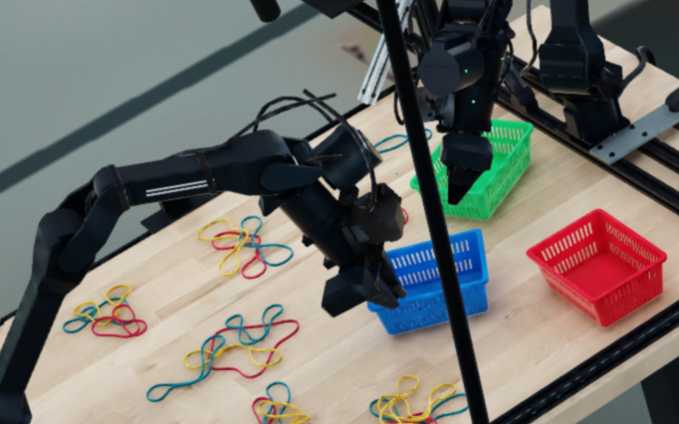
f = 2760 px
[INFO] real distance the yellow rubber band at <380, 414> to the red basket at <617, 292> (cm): 32
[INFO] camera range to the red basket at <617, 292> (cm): 330
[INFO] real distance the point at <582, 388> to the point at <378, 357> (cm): 29
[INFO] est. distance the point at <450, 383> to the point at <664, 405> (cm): 65
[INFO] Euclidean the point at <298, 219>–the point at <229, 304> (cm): 37
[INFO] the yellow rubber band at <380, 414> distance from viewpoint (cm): 330
